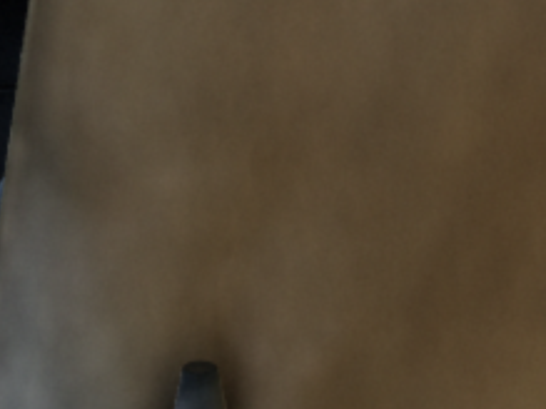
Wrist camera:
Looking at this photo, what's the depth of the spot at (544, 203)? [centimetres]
~14.5 centimetres.
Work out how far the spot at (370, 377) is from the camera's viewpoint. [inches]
~5.9 inches.
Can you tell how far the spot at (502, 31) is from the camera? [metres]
~0.139 metres.
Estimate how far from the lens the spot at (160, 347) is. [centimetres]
~14.7 centimetres.
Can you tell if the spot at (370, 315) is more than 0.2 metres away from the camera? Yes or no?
No.
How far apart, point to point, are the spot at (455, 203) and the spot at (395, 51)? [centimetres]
~2.5 centimetres.
